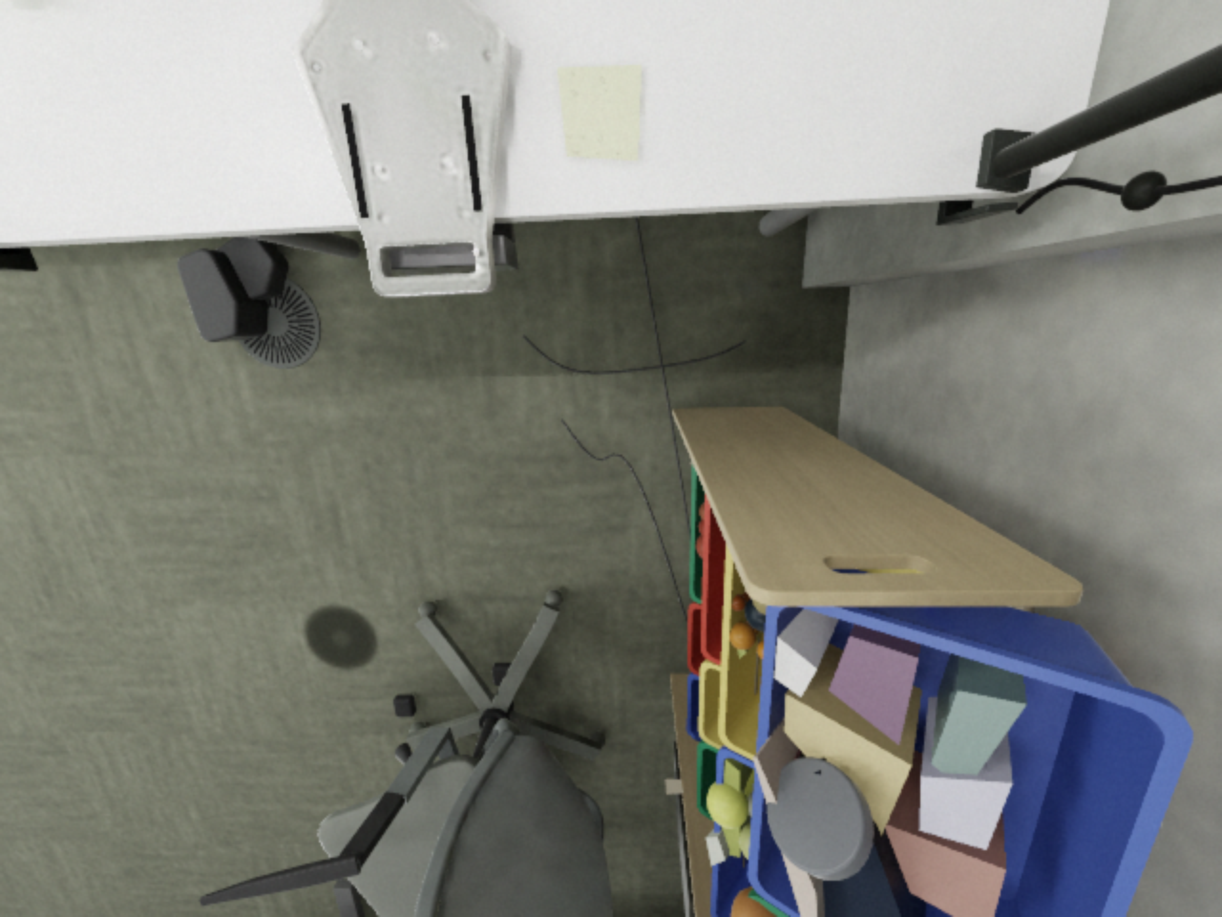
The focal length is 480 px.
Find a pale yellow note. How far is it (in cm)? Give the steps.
Position in the image: (589, 90)
Edge pixels: (561, 112), (639, 112)
Size in the image = 639 − 561 = 78 px
Real size ≈ 7.3 cm
Depth = focal length × real size ÷ size in the image = 480 × 7.3 ÷ 78 = 44.9 cm
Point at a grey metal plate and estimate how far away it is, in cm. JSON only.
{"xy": [428, 151], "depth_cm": 44.9}
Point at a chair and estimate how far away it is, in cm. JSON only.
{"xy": [400, 858], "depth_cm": 113.6}
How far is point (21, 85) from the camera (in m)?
0.467
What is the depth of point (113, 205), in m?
0.494
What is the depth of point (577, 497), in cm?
135.4
